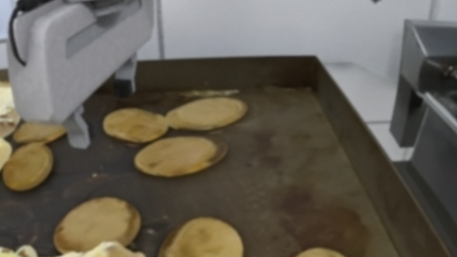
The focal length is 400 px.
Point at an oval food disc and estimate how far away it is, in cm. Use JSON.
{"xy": [200, 156], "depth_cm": 45.1}
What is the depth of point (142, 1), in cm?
38.4
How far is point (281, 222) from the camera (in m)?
0.372
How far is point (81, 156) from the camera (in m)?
0.469
